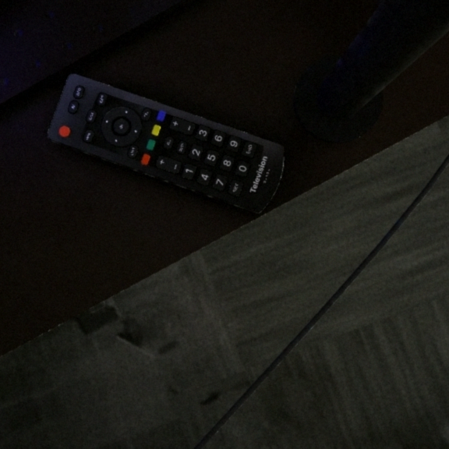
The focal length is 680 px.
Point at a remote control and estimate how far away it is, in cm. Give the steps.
Location: (187, 163)
Endpoints: (57, 105), (279, 182)
Apparent size = √((279 - 57)² + (182 - 105)²) = 235 px
Actual size ≈ 16.1 cm
Depth = focal length × actual size / apparent size = 680 × 16.1 / 235 = 46.6 cm
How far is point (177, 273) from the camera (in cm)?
128.5
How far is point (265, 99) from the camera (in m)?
0.491
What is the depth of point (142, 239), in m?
0.488
